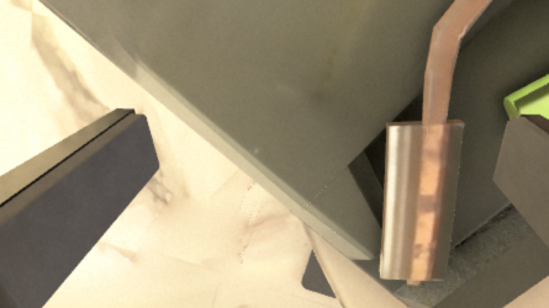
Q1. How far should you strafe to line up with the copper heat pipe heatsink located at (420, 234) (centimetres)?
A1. Around 4.0 cm right.

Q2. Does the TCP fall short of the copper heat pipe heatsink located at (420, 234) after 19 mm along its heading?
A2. yes

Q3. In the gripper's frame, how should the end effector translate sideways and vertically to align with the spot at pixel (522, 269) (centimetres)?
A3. It's 9.4 cm right and 8.3 cm down in the gripper's frame.

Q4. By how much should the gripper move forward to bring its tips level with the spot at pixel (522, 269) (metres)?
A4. That'd be 0.040 m.

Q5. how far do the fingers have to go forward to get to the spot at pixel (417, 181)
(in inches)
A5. About 1.5 in, forward only.

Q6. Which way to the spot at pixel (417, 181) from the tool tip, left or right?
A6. Right, as far as I can tell.

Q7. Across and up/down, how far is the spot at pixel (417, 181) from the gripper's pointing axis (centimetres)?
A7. The in-plane displacement from the gripper axis to the spot at pixel (417, 181) amounts to 3.7 cm right and 3.4 cm down.

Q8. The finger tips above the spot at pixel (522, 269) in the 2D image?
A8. Yes.

